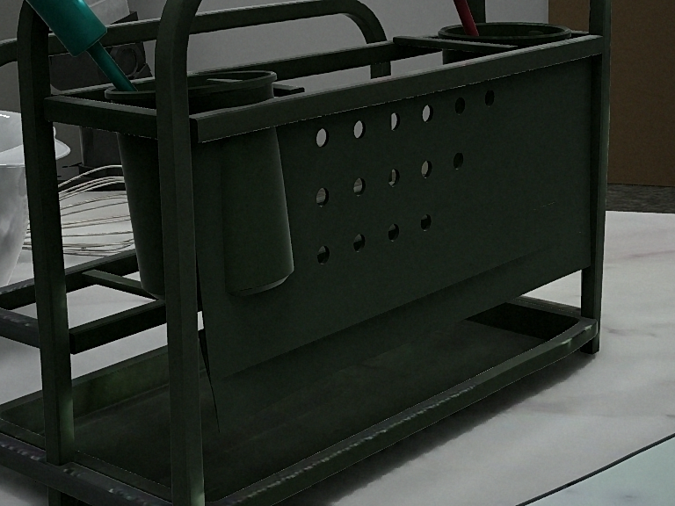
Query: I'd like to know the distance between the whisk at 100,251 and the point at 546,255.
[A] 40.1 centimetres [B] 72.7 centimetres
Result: [A] 40.1 centimetres
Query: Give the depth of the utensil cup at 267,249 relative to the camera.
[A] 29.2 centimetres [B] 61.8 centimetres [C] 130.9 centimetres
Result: [B] 61.8 centimetres
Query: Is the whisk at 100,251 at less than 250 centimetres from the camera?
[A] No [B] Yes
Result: [B] Yes
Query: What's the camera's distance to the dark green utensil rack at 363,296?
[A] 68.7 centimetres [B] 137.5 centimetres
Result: [A] 68.7 centimetres
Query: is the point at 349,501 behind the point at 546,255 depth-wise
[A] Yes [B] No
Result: [B] No
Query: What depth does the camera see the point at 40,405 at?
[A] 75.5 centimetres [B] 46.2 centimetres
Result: [A] 75.5 centimetres
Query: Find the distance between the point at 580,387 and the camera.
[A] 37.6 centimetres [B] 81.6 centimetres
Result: [B] 81.6 centimetres
